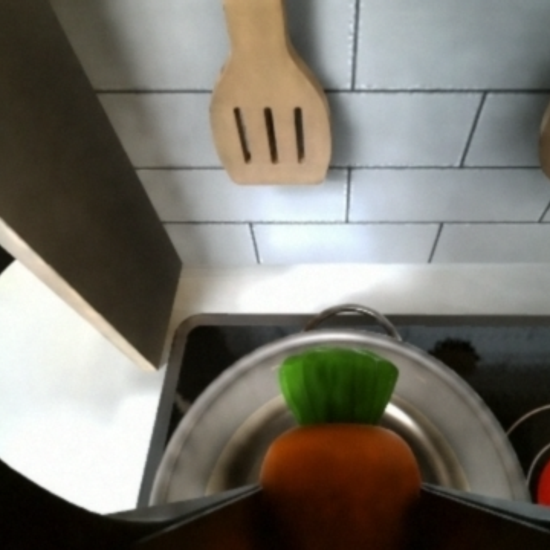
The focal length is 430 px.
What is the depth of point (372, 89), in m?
0.16
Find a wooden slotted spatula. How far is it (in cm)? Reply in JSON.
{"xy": [266, 58], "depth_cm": 12.7}
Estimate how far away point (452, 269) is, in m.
0.25
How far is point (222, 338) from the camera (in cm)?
22.5
